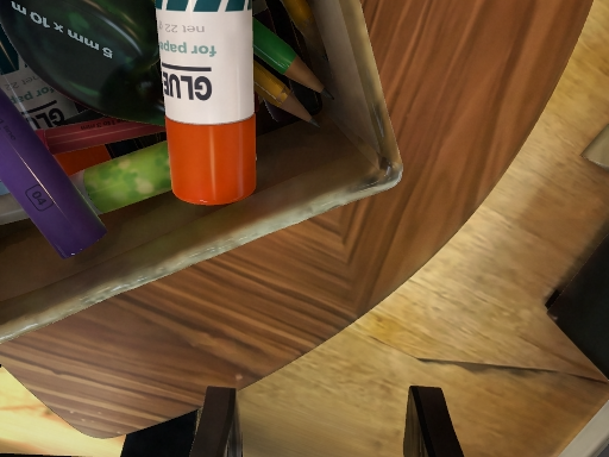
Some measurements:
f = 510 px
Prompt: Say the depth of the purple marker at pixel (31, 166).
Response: approx. 16.5 centimeters

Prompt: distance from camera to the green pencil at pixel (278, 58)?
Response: approx. 16.2 centimeters

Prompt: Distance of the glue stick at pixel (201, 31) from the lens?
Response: approx. 13.4 centimeters

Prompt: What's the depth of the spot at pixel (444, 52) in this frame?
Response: approx. 24.0 centimeters

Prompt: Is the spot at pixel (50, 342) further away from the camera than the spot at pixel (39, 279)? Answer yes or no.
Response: yes

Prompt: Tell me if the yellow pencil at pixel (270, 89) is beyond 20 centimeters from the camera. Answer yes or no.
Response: no

